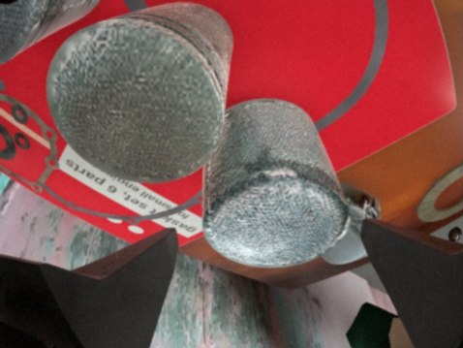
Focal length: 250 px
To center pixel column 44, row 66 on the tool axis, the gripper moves 119 millimeters left and 88 millimeters up.
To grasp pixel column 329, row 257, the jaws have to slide right.
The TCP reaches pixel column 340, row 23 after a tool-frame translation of 30 millimeters right, 97 millimeters up and 8 millimeters forward.
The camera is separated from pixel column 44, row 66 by 89 millimeters.
